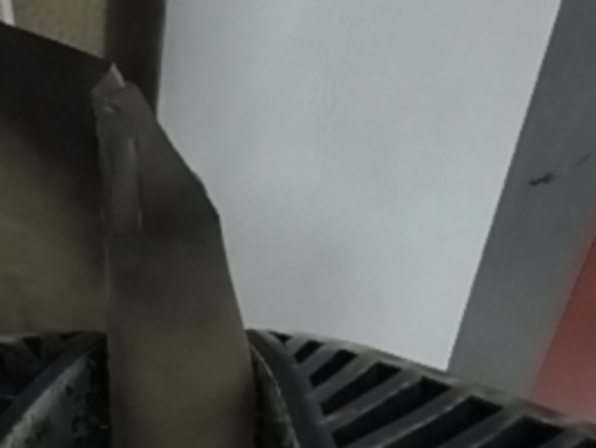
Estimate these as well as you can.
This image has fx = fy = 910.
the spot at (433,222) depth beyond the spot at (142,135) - 0.27 m
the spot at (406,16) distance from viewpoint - 0.26 m
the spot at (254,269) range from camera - 0.29 m
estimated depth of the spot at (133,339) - 0.06 m
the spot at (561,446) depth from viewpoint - 0.05 m
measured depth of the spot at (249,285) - 0.29 m
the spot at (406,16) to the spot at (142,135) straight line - 0.21 m
